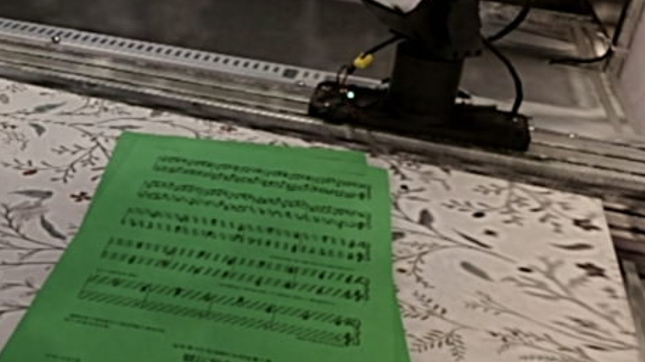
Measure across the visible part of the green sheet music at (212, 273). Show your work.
Real size ~ 21.0 cm
Endpoints: (67, 246), (392, 307)
Size in the image = sqrt((392 - 67)**2 + (307 - 246)**2) = 331 px
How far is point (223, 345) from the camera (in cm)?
41.3
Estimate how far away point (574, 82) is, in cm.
83.8
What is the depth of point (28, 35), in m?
0.835
